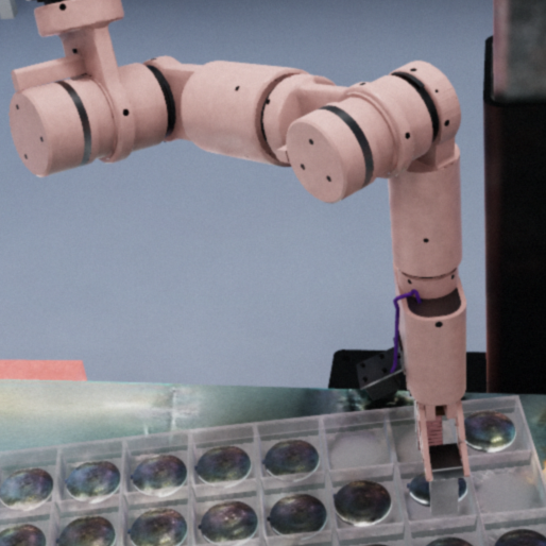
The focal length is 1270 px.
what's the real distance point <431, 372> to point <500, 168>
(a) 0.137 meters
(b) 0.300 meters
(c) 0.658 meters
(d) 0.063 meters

b

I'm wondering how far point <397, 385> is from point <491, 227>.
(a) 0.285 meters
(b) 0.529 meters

a

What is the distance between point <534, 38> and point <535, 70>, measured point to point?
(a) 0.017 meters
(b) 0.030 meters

b

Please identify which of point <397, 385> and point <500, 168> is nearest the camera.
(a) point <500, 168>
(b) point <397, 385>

b

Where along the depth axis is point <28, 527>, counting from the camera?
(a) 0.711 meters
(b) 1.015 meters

b

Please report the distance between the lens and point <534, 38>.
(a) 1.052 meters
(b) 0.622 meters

a

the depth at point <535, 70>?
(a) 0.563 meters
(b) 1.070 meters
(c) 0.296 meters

b

